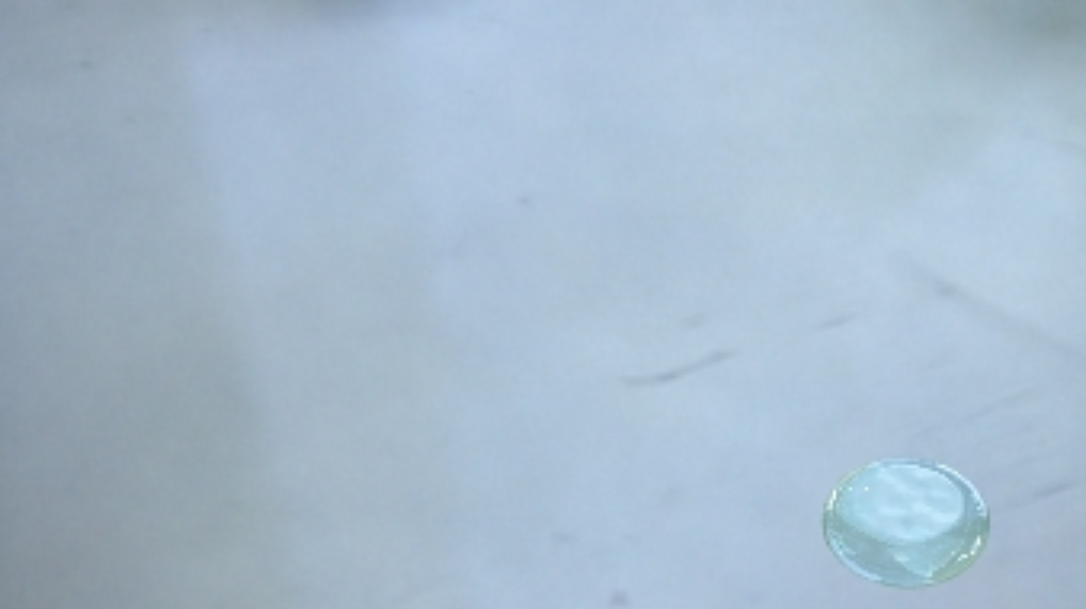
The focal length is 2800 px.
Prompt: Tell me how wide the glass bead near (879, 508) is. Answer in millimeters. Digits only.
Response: 18

